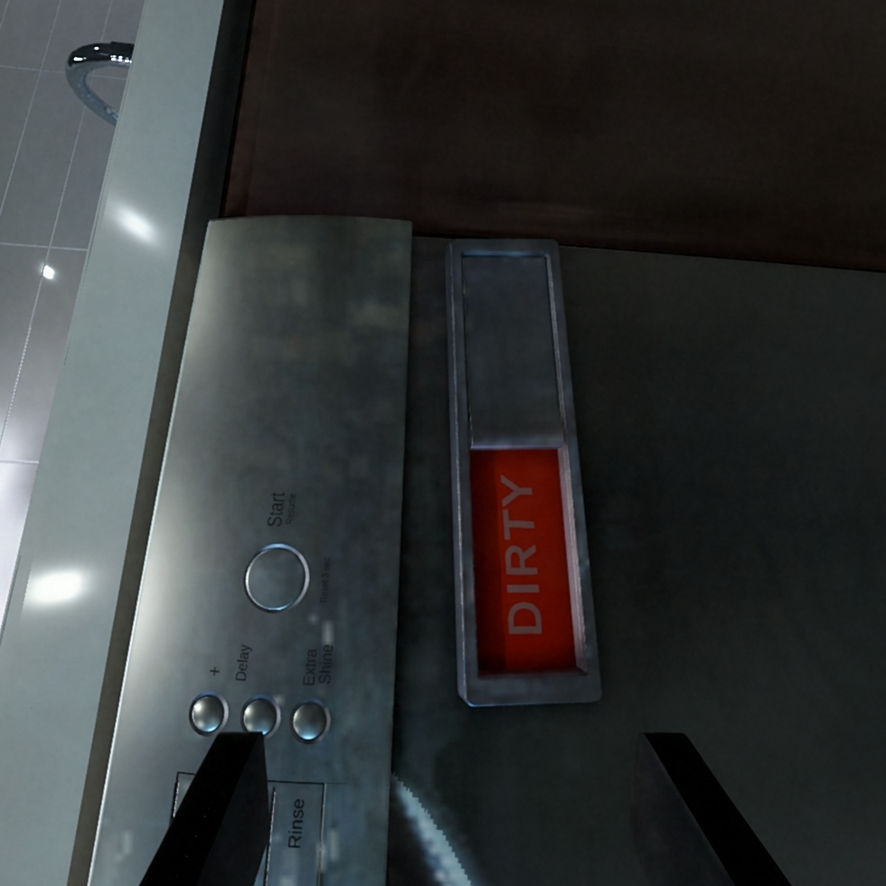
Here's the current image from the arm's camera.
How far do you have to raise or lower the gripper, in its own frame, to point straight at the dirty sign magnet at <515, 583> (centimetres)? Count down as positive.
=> 1.4
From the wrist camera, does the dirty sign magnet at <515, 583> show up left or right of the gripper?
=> right
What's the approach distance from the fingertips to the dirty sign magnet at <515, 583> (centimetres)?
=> 8.0
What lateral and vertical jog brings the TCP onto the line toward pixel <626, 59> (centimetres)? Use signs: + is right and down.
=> (12.1, -24.0)
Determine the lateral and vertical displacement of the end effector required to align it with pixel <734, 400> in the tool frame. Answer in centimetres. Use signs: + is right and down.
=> (13.7, -4.7)
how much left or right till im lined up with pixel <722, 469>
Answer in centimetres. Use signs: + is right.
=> 12.5
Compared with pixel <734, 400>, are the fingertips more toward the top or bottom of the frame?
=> bottom
